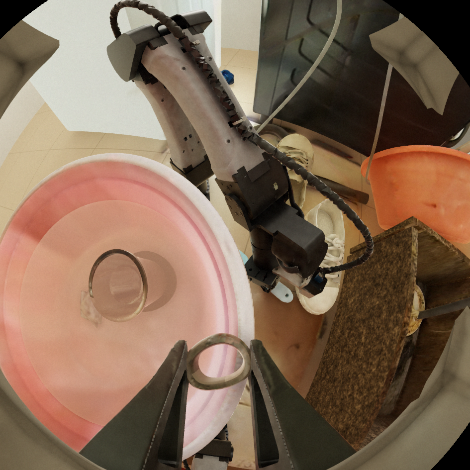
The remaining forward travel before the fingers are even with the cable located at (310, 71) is 9.9 in.
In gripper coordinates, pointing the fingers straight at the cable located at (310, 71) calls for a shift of 5.5 in right and 9.0 in up.
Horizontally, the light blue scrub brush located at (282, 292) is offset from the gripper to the right.
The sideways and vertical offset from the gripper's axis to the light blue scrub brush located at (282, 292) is 5.5 in right and 7.4 in down.
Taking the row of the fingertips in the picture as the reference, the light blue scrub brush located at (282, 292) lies above it.
